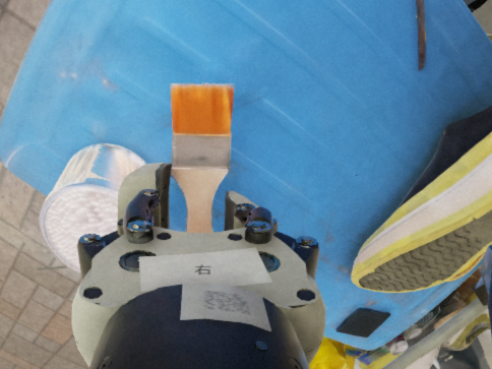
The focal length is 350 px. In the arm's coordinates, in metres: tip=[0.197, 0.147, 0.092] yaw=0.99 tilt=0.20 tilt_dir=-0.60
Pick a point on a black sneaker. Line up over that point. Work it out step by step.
Black sneaker: pixel (440, 236)
Spot straight below the gripper: (198, 141)
Gap right in the picture ≈ 0.195 m
Gap up in the picture ≈ -0.047 m
Picture right, in the arm's axes = (cos(yaw), sin(yaw)) = (cos(0.99), sin(0.99)) = (0.549, 0.836)
Picture up, in the arm's axes = (-sin(yaw), cos(yaw)) = (-0.836, 0.549)
Move = gap right × picture right + gap up × picture up = 0.195 × (0.549, 0.836) + (-0.047) × (-0.836, 0.549) = (0.146, 0.137) m
Target = tip + move = (0.197, 0.147) + (0.146, 0.137) = (0.343, 0.284) m
Length of the move = √(0.146² + 0.137²) = 0.200 m
Lined up to begin with (within 0.02 m)? 0.200 ≥ 0.02, so no
